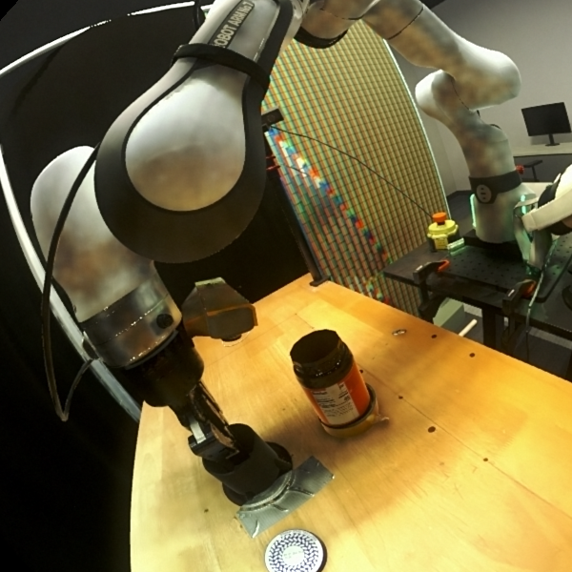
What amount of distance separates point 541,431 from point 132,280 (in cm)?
41.3

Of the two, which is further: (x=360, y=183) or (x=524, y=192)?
(x=360, y=183)

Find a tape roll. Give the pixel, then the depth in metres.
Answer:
(357, 431), 0.298 metres

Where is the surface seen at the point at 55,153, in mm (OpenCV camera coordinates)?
(-808, -443, 645)

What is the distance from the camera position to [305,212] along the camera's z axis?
112.4 centimetres

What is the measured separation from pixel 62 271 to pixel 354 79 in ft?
4.625

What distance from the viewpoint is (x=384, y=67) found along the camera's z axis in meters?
1.072

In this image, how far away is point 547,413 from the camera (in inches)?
7.10

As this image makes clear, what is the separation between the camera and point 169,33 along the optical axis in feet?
2.221

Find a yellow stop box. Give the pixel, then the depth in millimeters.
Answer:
[444,229], 629 millimeters

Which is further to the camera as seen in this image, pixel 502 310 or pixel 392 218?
pixel 392 218

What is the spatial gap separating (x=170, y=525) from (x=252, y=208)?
41.1 cm

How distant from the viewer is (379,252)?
128.3cm

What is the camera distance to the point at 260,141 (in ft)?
0.471

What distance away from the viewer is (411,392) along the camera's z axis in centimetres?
32.3

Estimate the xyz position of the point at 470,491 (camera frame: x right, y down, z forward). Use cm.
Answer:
(17.0, 20.0, 17.0)

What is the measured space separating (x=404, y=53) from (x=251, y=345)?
0.693 meters

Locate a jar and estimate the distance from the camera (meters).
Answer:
[322, 373], 0.274 meters

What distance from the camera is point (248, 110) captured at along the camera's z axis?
132 mm
